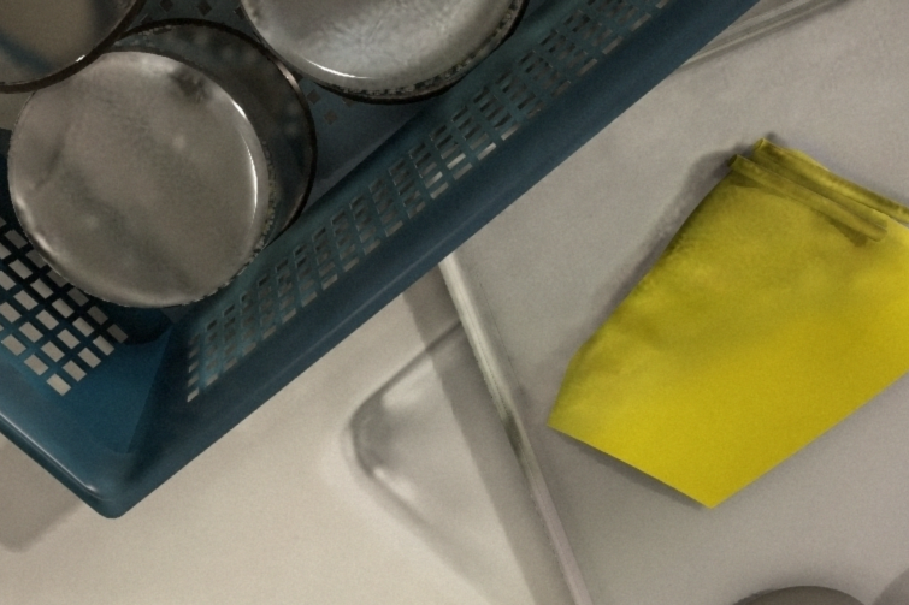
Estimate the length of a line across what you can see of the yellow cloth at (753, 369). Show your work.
Physical size ≈ 13.1 cm
Endpoints: (664, 482), (889, 199)
Size in the image = √((889 − 664)² + (482 − 199)²) = 362 px
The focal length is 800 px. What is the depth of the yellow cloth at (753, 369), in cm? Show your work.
Distance = focal length × physical size / size in the image = 800 × 13.1 / 362 = 29.0 cm
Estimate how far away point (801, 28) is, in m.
0.266
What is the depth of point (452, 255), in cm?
28.8
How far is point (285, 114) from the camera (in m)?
0.256
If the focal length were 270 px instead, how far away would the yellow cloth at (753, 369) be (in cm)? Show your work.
Distance = focal length × physical size / size in the image = 270 × 13.1 / 362 = 9.8 cm
